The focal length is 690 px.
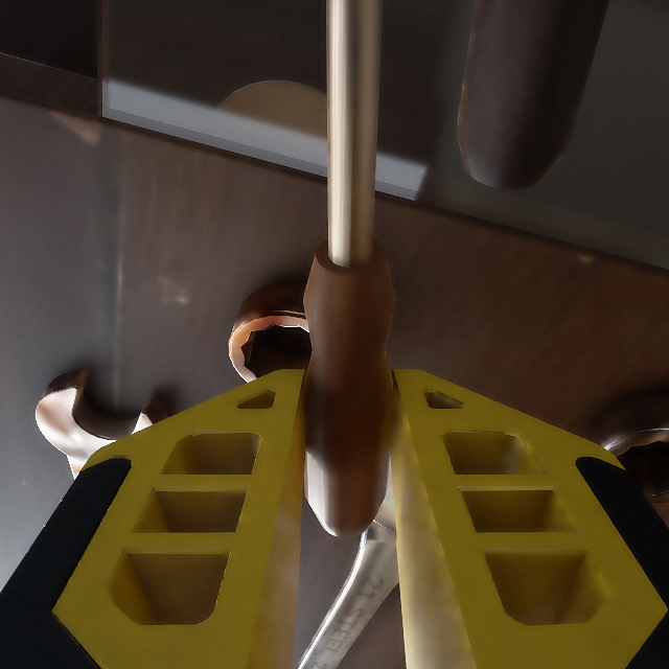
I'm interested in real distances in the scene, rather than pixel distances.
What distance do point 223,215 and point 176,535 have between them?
3.51 inches

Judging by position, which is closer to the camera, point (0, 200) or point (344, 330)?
point (344, 330)

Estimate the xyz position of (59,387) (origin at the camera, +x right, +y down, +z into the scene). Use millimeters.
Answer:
(-74, 14, 187)

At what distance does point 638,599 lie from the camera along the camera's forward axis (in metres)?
0.066

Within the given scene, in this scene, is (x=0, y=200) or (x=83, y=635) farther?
(x=0, y=200)

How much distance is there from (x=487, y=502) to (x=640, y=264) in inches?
3.31

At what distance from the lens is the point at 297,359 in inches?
6.88

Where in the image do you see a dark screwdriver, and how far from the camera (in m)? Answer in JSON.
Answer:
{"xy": [511, 131], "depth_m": 0.108}

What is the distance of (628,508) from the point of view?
78mm

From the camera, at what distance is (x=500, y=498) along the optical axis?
0.272ft

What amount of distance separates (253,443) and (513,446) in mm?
35

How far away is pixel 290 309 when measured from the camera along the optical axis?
15.1 centimetres

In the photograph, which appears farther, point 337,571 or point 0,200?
point 337,571

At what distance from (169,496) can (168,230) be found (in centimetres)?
8.5

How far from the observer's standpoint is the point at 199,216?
0.494 ft

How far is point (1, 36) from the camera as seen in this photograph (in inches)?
8.68

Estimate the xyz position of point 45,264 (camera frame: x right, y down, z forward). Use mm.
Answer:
(-69, -17, 166)

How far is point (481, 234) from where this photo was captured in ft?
0.474
